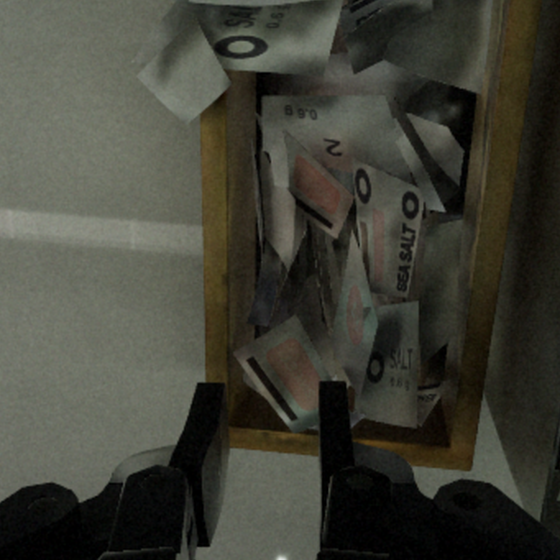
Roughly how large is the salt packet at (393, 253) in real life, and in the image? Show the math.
Actual size ≈ 3.7 cm
Edges: (387, 174), (397, 297)
Size in the image = √((397 − 387)² + (297 − 174)²) = 123 px
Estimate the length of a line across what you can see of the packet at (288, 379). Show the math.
Actual size ≈ 2.2 cm
Edges: (263, 395), (321, 360)
Size in the image = √((321 − 263)² + (395 − 360)²) = 68 px
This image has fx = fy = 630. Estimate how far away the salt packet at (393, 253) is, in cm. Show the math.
Distance from the camera = focal length × actual size ÷ size in the image = 630 × 3.7 ÷ 123 = 19.0 cm
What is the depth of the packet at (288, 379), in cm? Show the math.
Distance from the camera = focal length × actual size ÷ size in the image = 630 × 2.2 ÷ 68 = 20.4 cm
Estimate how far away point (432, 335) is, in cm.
20.0
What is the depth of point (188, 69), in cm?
16.8
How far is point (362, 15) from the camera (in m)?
0.173
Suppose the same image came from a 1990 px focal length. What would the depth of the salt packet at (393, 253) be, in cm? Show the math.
Distance from the camera = focal length × actual size ÷ size in the image = 1990 × 3.7 ÷ 123 = 59.9 cm
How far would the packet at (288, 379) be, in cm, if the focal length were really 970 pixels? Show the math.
Distance from the camera = focal length × actual size ÷ size in the image = 970 × 2.2 ÷ 68 = 31.4 cm
